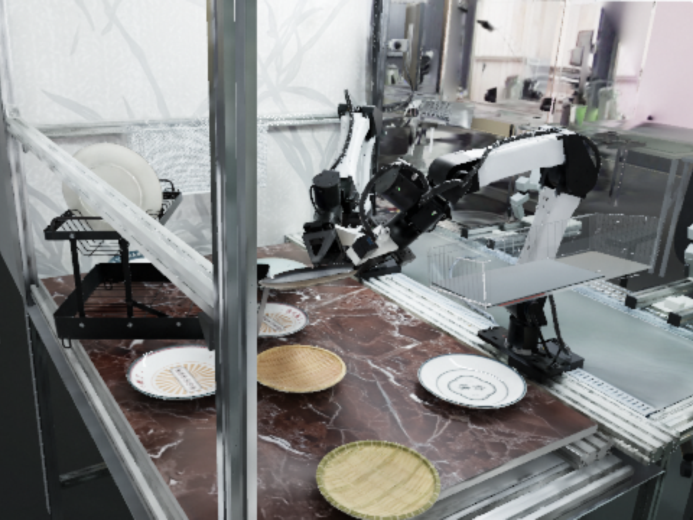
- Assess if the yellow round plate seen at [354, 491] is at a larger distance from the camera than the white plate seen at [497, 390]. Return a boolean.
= false
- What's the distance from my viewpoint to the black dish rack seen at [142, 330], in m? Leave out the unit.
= 1.3
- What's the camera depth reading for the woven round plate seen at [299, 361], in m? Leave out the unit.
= 1.3
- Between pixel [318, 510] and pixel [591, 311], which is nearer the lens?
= pixel [318, 510]
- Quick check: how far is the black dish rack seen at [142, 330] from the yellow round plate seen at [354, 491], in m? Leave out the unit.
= 0.6
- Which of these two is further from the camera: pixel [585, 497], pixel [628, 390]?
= pixel [628, 390]
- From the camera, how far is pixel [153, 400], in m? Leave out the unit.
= 1.2
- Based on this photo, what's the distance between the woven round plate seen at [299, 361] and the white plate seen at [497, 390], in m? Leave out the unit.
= 0.4
